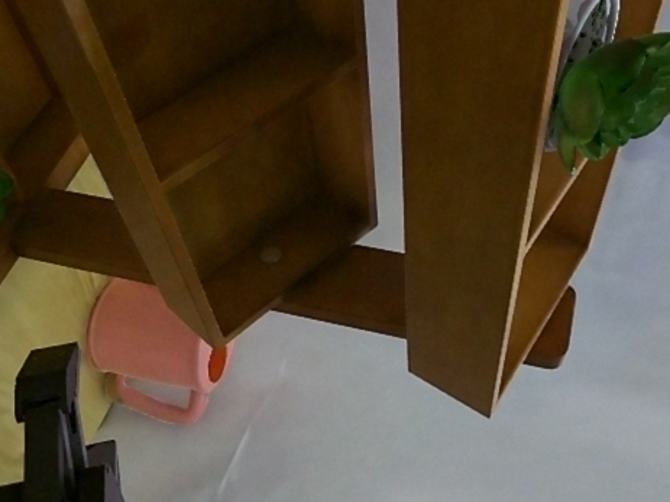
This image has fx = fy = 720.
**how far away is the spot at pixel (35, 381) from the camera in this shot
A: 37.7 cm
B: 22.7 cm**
A

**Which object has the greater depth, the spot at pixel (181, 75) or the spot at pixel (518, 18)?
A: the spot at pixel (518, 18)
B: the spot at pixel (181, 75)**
B

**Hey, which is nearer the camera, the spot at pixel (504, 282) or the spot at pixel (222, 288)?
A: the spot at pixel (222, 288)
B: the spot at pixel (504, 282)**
B

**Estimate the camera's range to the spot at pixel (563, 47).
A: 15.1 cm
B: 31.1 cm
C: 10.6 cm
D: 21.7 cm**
D

